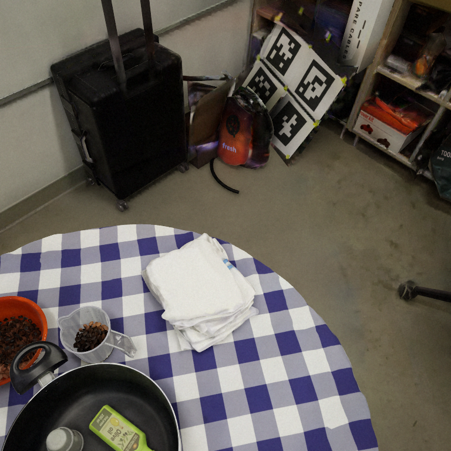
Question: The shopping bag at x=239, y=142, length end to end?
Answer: About 14.7 inches

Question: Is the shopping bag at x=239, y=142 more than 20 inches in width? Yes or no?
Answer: No

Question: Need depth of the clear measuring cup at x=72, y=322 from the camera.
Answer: About 27.4 inches

